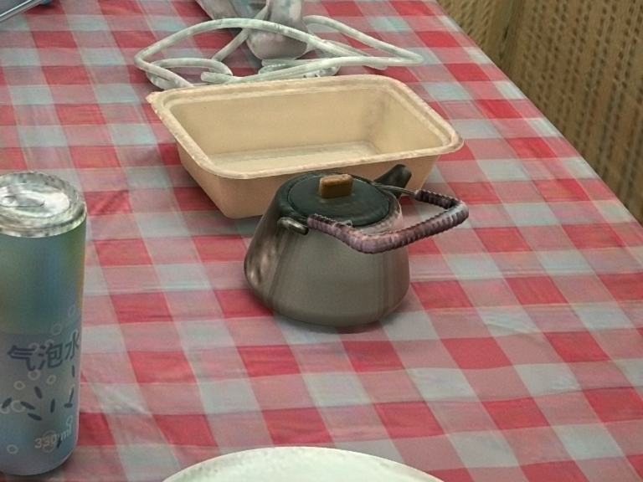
### Find the real distance, not the image one, between the white handheld appliance at pixel (x=281, y=19) and the dark grey teapot at pixel (x=374, y=274).
A) 0.34 m
B) 0.48 m
A

### please estimate depth for the spot at (x=360, y=120)
A) 0.78 m
B) 1.89 m
C) 1.21 m
C

### The white handheld appliance at pixel (x=281, y=19) is how far from the camera?
A) 2.04 m
B) 1.28 m
B

### Please give distance of the spot at (x=582, y=453) from the spot at (x=81, y=105).
A) 0.90 m
B) 0.48 m
C) 0.25 m
B

